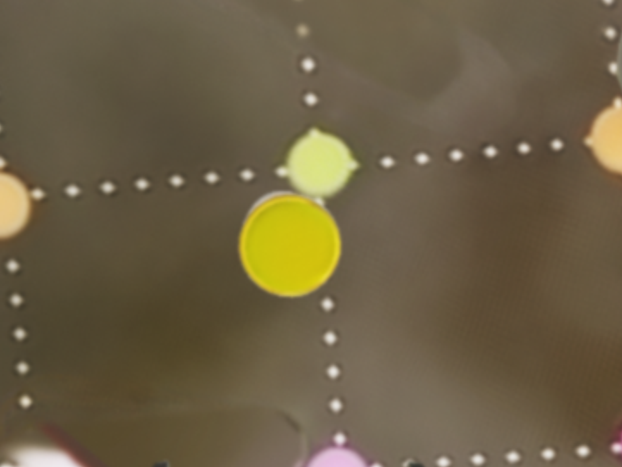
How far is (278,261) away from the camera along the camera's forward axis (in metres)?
0.187

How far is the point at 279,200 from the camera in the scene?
18.7 centimetres

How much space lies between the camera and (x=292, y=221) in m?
0.187

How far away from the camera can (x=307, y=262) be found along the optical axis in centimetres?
18.8

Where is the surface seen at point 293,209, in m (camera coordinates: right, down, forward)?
(-0.003, -0.004, 0.187)

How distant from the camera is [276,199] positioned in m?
0.187

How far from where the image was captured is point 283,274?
18.8 cm

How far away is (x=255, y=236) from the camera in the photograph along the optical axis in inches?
7.37

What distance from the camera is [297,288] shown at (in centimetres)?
18.8

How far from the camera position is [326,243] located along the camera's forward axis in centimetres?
18.8
